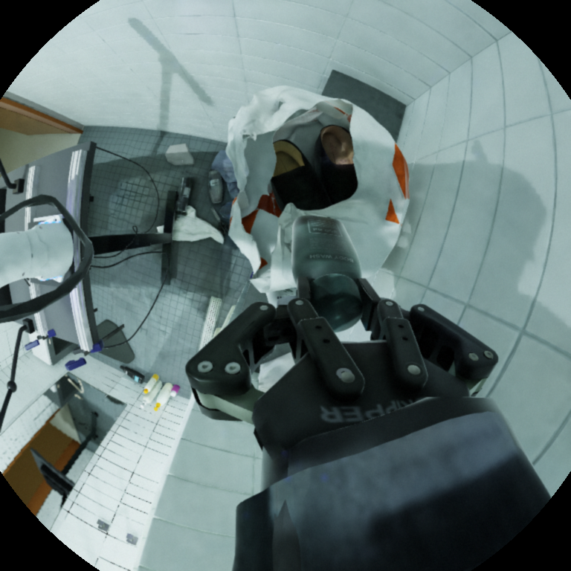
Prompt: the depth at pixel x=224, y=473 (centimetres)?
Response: ~26.0 cm

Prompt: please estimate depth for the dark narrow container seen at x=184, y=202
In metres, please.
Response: ~1.256 m

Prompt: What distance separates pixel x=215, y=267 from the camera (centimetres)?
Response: ~140.3 cm

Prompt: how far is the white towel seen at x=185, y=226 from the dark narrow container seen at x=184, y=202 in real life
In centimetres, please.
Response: ~14.8 cm

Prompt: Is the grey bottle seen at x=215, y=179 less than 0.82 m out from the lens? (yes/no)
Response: no

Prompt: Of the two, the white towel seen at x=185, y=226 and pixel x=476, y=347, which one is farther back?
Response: the white towel seen at x=185, y=226

